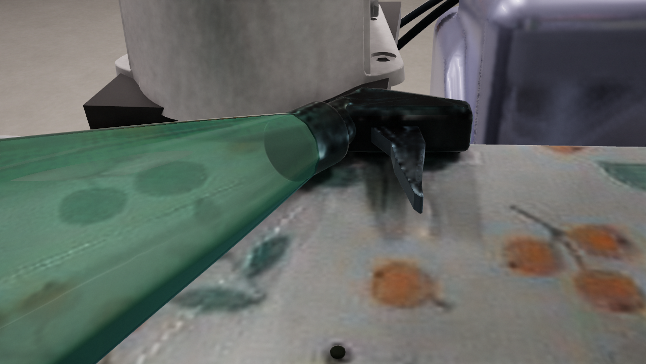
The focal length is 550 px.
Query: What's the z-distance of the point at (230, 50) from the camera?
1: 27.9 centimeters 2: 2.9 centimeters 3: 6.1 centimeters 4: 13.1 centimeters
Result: 1
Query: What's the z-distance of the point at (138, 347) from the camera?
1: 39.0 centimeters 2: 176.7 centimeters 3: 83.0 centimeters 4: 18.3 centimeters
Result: 4
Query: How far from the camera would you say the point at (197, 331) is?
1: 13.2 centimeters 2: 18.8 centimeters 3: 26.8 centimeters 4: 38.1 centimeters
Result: 2
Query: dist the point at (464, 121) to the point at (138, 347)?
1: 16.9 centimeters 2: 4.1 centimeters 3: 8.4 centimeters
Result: 1
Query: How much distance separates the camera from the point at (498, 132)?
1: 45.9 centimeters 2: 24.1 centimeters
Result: 1
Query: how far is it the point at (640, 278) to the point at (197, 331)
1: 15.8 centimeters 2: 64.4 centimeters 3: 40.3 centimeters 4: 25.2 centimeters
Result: 1
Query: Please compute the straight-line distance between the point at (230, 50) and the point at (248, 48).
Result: 0.9 centimeters
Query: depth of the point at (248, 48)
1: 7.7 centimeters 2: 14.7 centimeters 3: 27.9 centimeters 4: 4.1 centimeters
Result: 3
